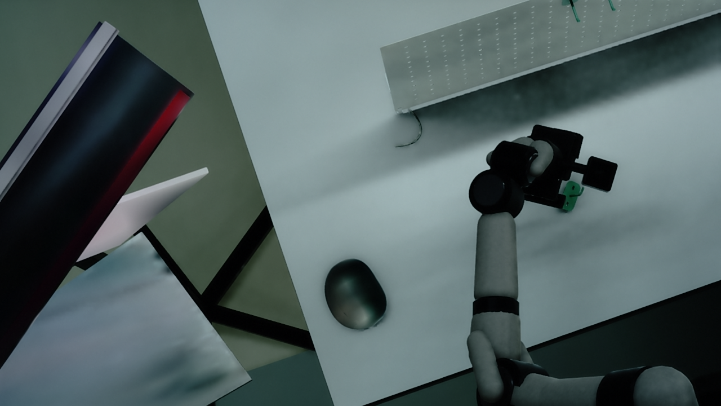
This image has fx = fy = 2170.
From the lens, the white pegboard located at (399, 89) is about 316 centimeters away.
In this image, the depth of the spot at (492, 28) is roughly 300 centimeters.
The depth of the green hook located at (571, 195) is 323 centimeters.
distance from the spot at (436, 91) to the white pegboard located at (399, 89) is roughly 9 centimeters
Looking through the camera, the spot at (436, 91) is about 323 centimeters away.
